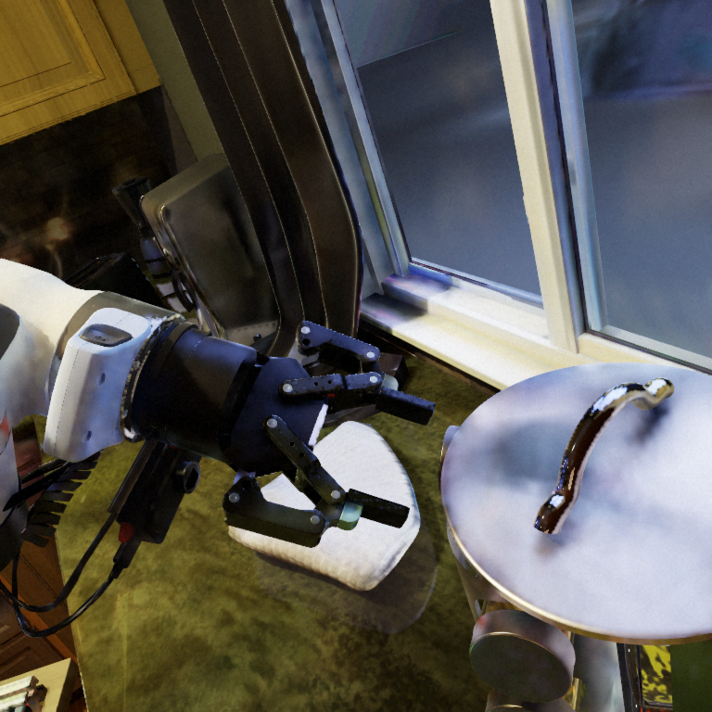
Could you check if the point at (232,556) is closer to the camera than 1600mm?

Yes.

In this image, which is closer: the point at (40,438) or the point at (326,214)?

The point at (326,214).

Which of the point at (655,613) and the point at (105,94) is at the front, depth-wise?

The point at (655,613).

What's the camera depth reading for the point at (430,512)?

745mm.

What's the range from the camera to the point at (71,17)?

1376mm.

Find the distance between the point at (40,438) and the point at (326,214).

786mm.

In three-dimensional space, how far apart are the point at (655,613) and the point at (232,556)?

643mm.

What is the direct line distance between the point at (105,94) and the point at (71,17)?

167mm.

